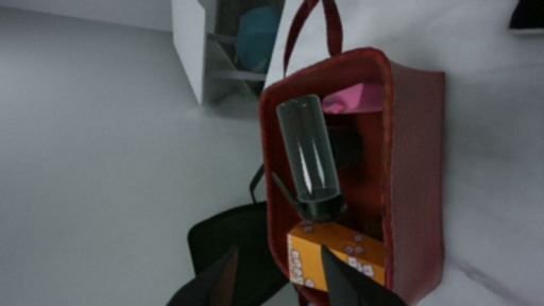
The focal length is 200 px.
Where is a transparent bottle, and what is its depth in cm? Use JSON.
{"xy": [304, 132], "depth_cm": 31.2}
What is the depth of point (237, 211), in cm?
106.5
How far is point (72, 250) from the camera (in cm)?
87.4
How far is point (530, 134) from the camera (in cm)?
22.1
